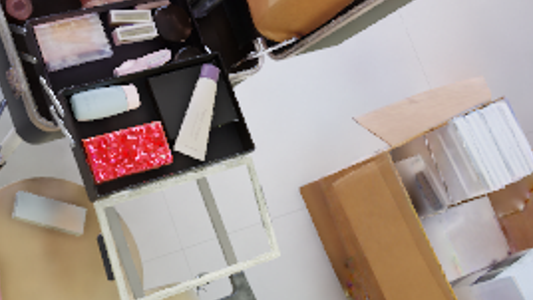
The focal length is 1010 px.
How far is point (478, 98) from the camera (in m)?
2.146
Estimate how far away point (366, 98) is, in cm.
243.0
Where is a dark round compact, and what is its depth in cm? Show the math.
Pixel: (166, 22)
Edges: (157, 11), (184, 39)
Apparent span = √((184 − 157)² + (39 − 11)²) = 39 px
Actual span ≈ 5.9 cm
Distance = focal length × actual span ÷ apparent span = 1010 × 5.9 ÷ 39 = 152.8 cm
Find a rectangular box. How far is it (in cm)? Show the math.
Pixel: (74, 219)
Edges: (14, 204), (83, 222)
Apparent span = √((83 − 14)² + (222 − 204)²) = 71 px
Actual span ≈ 11.6 cm
Distance = focal length × actual span ÷ apparent span = 1010 × 11.6 ÷ 71 = 165.0 cm
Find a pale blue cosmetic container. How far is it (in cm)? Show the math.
Pixel: (110, 98)
Edges: (71, 108), (127, 97)
Apparent span = √((127 − 71)² + (108 − 97)²) = 57 px
Actual span ≈ 8.3 cm
Distance = focal length × actual span ÷ apparent span = 1010 × 8.3 ÷ 57 = 147.1 cm
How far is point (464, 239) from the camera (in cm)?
216.8
